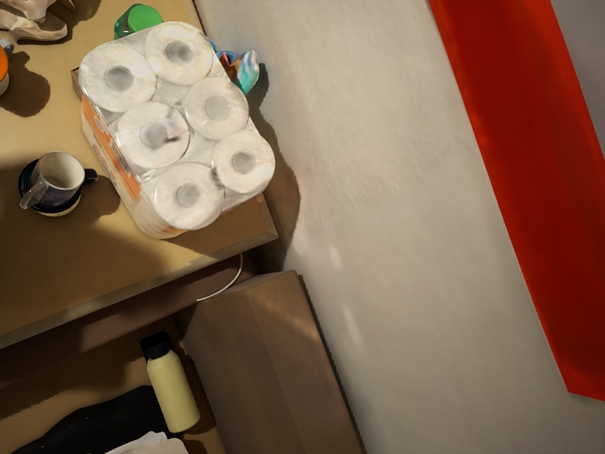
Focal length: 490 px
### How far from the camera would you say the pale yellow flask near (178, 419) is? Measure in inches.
Approximately 47.0 in.

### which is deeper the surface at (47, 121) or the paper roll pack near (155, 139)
The surface at (47, 121).

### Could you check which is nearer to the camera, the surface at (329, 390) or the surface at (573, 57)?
The surface at (573, 57).

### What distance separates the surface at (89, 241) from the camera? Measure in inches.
Approximately 38.9 in.

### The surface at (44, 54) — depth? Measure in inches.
Approximately 38.7 in.

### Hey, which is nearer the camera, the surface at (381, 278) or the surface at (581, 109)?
The surface at (581, 109).

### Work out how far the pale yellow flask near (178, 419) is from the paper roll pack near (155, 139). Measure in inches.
Approximately 29.4 in.

